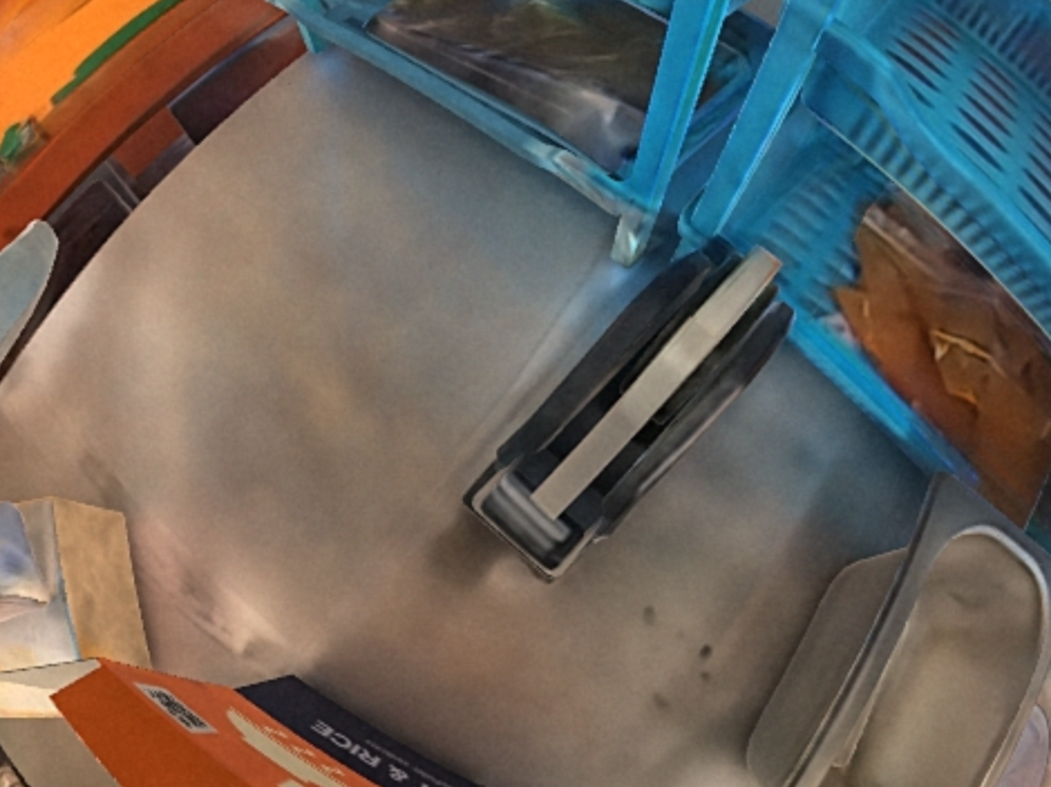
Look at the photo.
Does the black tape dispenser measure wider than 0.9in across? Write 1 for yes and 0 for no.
1
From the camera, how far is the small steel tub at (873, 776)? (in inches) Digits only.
8
